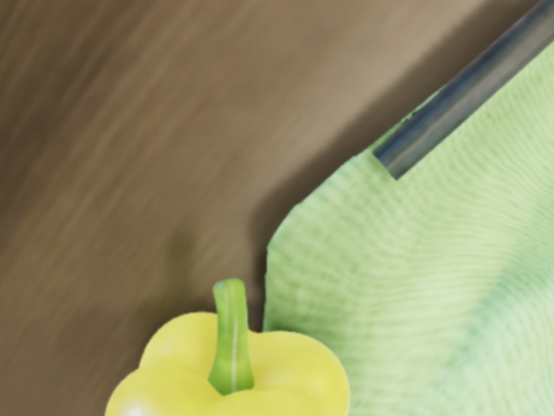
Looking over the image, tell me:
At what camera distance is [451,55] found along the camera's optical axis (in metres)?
0.129

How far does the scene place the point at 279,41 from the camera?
126 mm

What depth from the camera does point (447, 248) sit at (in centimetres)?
13.7

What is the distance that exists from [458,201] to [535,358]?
0.139 feet

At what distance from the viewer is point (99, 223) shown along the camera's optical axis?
134mm

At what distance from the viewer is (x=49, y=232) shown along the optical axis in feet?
0.439

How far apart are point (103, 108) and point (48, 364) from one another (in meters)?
0.063

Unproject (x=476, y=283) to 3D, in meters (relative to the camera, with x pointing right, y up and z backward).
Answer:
(0.046, -0.016, -0.140)

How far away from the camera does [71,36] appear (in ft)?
0.404

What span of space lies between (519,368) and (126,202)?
98mm

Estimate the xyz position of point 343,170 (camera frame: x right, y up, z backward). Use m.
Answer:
(0.013, 0.007, -0.124)

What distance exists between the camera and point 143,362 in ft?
0.404

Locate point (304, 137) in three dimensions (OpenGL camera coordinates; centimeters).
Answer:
(0.6, 1.5, -13.2)

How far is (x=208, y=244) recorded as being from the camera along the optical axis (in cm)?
13.7

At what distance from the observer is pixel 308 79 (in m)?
0.129
